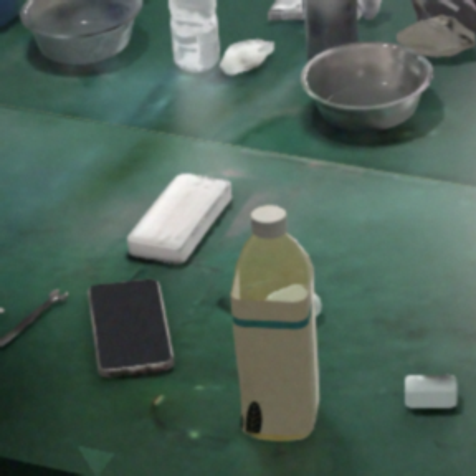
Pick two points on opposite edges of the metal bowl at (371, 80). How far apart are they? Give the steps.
Physical size ≈ 14.5 cm
Edge pixels: (302, 85), (426, 85)
Size in the image = 426 − 302 = 124 px
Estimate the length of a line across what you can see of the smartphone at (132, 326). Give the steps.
Physical size ≈ 7.5 cm
Edge pixels: (92, 332), (166, 322)
Size in the image = √((166 − 92)² + (332 − 322)²) = 75 px
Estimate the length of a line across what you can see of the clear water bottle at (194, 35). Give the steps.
Physical size ≈ 5.7 cm
Edge pixels: (171, 37), (218, 33)
Size in the image = √((218 − 171)² + (37 − 33)²) = 47 px
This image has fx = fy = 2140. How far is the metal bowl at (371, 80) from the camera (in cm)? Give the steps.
Depth = focal length × physical size / size in the image = 2140 × 14.5 / 124 = 250.2 cm
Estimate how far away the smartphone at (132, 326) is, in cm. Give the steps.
Depth = focal length × physical size / size in the image = 2140 × 7.5 / 75 = 214.0 cm
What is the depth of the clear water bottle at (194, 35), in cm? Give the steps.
Depth = focal length × physical size / size in the image = 2140 × 5.7 / 47 = 259.5 cm
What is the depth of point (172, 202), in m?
2.34
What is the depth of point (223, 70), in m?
2.63
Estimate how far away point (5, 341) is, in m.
2.15
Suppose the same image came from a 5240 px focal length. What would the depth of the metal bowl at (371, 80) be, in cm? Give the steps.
Depth = focal length × physical size / size in the image = 5240 × 14.5 / 124 = 612.7 cm
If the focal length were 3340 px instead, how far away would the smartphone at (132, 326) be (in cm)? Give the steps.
Depth = focal length × physical size / size in the image = 3340 × 7.5 / 75 = 334.0 cm
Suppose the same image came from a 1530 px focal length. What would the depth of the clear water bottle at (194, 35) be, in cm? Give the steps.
Depth = focal length × physical size / size in the image = 1530 × 5.7 / 47 = 185.6 cm
